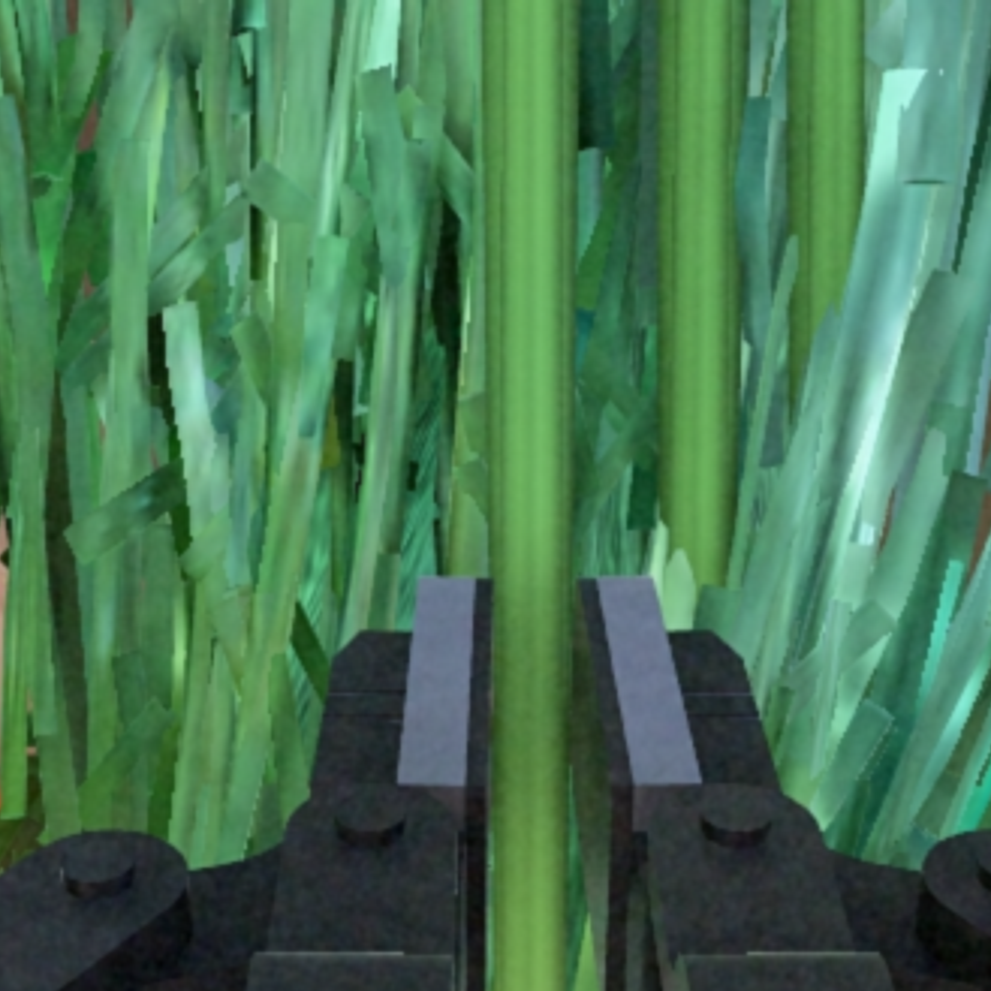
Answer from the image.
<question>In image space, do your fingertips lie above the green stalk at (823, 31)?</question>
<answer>No</answer>
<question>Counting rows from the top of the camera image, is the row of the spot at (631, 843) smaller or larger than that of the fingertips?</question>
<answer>Larger</answer>
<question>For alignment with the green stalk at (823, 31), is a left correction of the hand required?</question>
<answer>No</answer>
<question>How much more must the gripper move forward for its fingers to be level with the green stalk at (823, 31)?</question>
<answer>1.8 in</answer>
